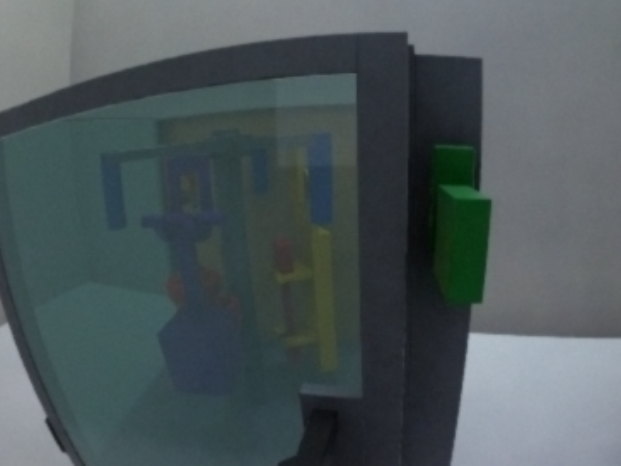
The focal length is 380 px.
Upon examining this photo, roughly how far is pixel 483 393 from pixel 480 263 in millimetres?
288

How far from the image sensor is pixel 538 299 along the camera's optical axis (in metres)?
0.382

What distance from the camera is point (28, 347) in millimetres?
153

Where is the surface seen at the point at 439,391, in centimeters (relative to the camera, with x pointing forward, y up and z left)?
(13.0, -6.0, -4.7)

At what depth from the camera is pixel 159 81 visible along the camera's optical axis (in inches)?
3.86

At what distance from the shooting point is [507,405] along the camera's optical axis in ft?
0.926

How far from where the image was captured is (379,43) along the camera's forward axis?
3.20 inches

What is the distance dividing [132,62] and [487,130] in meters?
0.516

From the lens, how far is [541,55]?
0.319 meters

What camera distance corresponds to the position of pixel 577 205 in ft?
1.120

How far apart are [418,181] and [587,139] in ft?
1.119

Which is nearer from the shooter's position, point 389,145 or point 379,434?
point 389,145

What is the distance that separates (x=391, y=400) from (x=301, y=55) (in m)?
0.098

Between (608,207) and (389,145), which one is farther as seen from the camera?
(608,207)

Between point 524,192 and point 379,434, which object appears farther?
point 524,192

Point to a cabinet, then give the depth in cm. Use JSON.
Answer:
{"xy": [268, 193], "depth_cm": 9.9}

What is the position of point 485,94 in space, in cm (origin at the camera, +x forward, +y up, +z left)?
(35.4, 14.8, -17.8)

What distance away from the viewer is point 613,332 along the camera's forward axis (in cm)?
35.1
